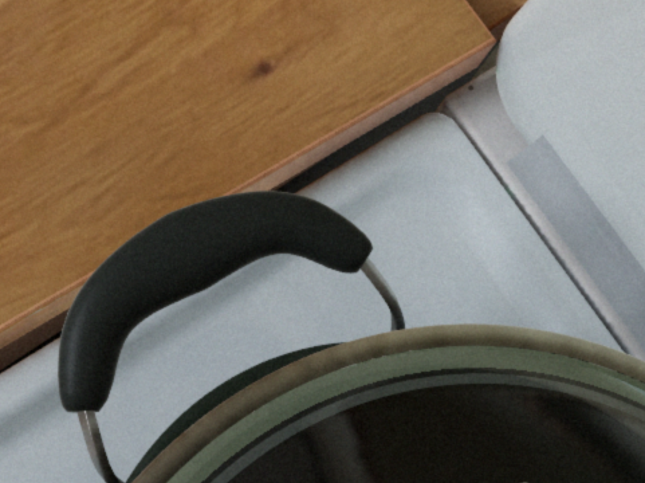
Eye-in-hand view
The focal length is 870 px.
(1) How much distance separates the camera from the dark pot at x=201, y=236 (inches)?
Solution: 8.1 in
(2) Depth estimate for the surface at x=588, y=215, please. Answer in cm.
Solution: 32.9 cm
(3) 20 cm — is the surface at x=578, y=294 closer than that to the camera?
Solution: no
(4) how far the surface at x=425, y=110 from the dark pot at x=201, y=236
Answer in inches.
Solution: 13.6 in
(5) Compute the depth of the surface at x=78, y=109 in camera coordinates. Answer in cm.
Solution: 29.4 cm
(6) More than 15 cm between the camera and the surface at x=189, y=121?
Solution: yes
